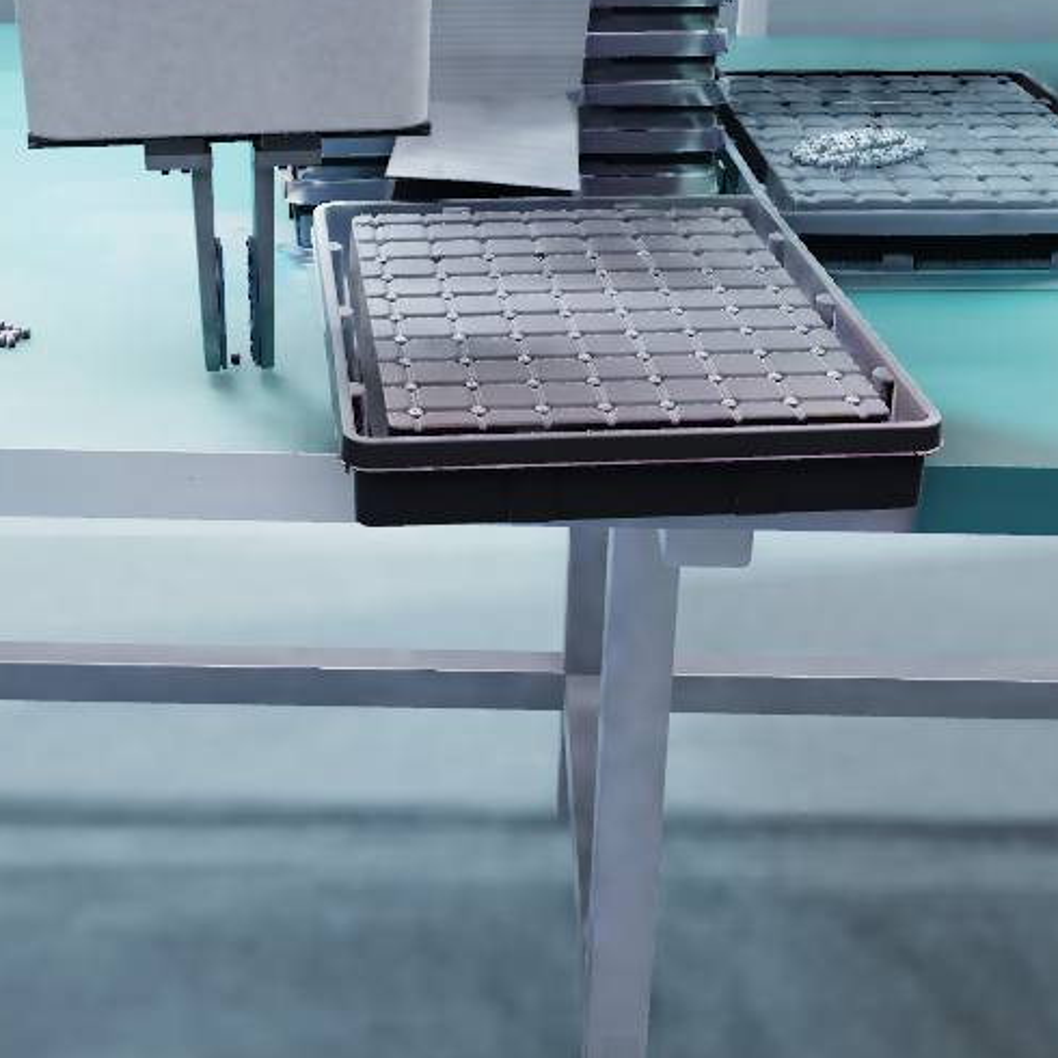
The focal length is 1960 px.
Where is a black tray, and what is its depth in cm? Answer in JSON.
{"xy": [454, 476], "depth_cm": 70.6}
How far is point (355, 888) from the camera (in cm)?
165.6
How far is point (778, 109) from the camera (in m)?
1.123
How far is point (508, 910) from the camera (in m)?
1.633
